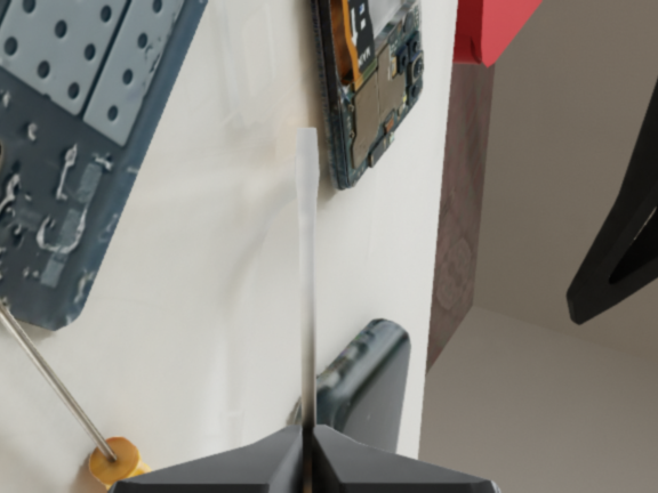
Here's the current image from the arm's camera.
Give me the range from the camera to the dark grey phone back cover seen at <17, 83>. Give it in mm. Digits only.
220
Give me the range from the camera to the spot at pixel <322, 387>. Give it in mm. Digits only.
418
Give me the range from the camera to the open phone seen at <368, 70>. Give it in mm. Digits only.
370
